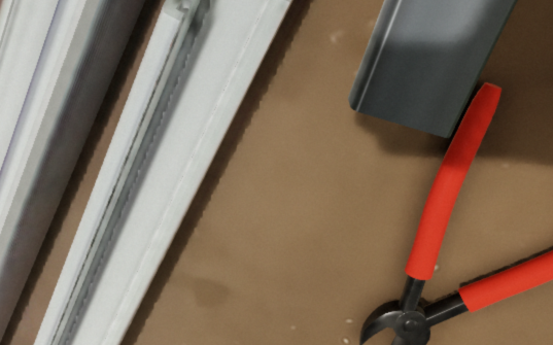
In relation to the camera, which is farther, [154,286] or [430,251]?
[154,286]

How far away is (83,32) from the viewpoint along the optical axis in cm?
16.3

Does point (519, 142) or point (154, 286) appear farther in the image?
point (154, 286)

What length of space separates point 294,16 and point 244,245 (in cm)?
11.4

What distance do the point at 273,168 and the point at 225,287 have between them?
0.076m

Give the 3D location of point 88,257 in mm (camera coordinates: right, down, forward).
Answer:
(-79, 36, 203)

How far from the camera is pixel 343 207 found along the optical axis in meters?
0.230

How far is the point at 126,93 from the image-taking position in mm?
218

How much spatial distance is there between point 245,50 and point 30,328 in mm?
226

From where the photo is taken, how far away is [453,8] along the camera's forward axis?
106 millimetres

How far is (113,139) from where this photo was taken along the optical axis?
171mm

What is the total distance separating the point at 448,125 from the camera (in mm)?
118

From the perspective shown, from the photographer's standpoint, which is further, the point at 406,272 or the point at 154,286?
the point at 154,286

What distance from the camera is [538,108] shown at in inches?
7.89

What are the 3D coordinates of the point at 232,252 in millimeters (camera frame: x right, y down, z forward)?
(-23, 41, 248)

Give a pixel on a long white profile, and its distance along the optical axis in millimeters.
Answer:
(125, 216), 205 millimeters

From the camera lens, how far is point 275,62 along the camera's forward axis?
205 mm

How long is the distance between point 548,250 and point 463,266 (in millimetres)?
38

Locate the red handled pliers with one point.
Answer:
[447,180]
